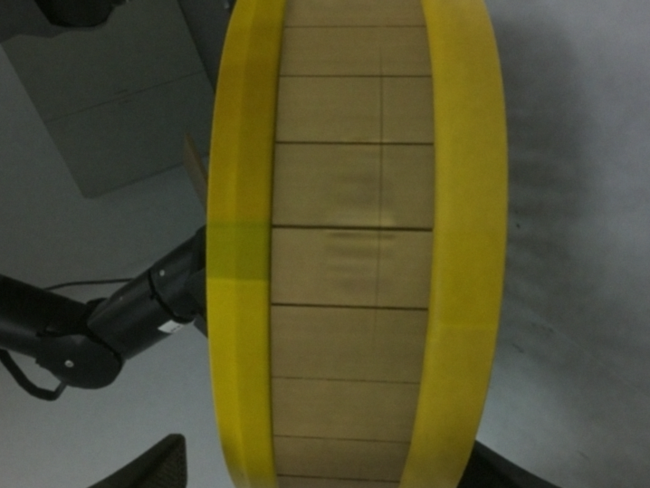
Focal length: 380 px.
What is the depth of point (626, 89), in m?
0.123
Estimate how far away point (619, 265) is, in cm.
14.9
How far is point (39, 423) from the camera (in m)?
1.205
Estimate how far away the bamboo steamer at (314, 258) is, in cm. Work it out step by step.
Physical size ≈ 6.5 cm
Opposite edges: (206, 258), (504, 258)
Apparent size = 504 − 206 = 298 px
Distance from the camera = focal length × physical size ÷ apparent size = 380 × 6.5 ÷ 298 = 8.3 cm
